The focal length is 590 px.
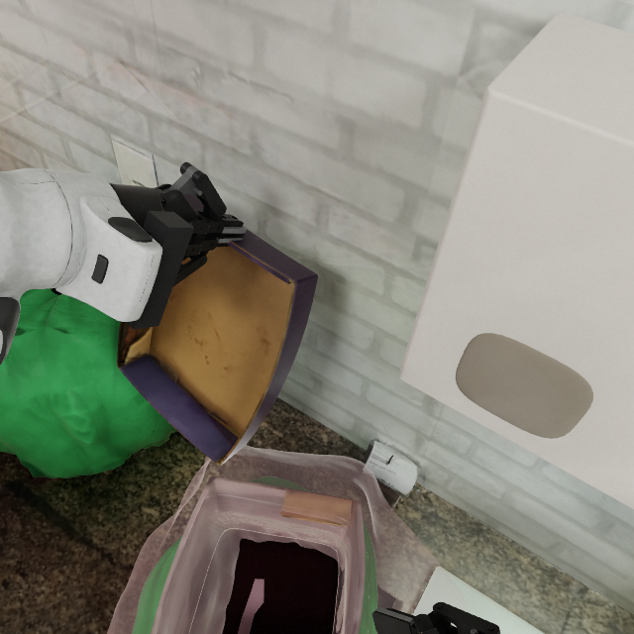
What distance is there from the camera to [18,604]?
81.0 centimetres

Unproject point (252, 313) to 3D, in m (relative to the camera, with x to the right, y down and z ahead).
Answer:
(-0.073, -0.004, 0.663)

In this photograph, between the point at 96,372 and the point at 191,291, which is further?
the point at 96,372

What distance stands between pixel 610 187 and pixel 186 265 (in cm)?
37.6

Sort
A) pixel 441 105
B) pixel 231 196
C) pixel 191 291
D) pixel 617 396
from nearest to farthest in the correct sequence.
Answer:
pixel 617 396 < pixel 441 105 < pixel 191 291 < pixel 231 196

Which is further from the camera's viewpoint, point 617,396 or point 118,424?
point 118,424

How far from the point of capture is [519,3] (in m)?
0.42

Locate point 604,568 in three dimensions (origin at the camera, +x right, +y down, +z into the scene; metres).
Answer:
(0.401, 0.350, 0.816)

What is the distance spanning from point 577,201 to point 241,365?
0.44 meters

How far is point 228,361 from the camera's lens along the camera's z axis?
0.70 meters

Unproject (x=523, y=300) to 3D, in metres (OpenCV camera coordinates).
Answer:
(0.147, -0.012, 0.417)

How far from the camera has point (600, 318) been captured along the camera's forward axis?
390 millimetres

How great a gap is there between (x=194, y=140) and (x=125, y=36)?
134 millimetres

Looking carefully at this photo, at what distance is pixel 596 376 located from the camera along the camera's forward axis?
424mm

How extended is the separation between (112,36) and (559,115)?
1.834 feet

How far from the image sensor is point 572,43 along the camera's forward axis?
378mm

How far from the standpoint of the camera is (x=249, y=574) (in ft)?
2.60

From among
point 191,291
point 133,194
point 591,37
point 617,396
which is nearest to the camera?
point 591,37

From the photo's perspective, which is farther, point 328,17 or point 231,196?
point 231,196

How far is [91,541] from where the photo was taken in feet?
2.85

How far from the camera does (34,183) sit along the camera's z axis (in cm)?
40.0

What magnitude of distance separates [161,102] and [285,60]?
0.21 metres
